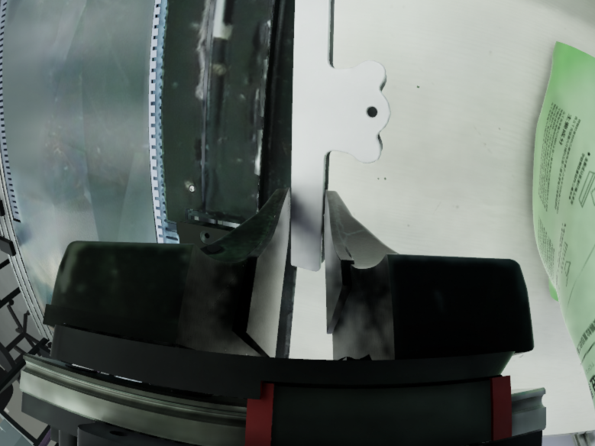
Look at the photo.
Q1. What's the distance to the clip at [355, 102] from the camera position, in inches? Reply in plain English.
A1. From the viewpoint of this photo, the clip at [355, 102] is 5 inches away.

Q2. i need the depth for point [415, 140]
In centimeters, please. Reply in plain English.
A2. The range from the camera to point [415, 140] is 27 centimeters.

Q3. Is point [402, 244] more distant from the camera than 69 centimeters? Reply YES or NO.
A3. NO.

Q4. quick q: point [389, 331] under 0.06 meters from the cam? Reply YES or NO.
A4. YES.

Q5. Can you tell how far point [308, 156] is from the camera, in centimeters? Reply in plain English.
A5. The camera is separated from point [308, 156] by 14 centimeters.

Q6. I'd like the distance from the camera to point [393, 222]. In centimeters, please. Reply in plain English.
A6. Seen from the camera, point [393, 222] lies at a depth of 30 centimeters.

